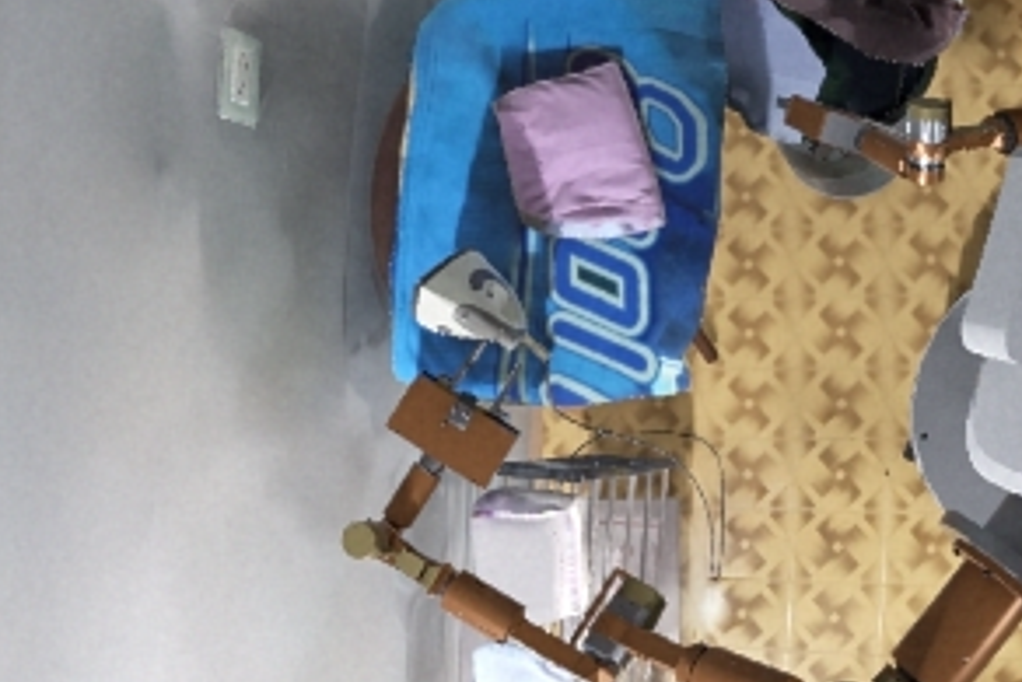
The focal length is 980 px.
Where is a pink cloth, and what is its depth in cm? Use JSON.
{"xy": [565, 183], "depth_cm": 132.4}
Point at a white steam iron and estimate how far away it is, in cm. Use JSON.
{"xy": [442, 306], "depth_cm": 118.5}
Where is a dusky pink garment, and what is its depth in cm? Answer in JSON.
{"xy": [901, 5], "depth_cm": 133.4}
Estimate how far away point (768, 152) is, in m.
2.10
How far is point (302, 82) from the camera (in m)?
1.45
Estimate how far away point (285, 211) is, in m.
1.42
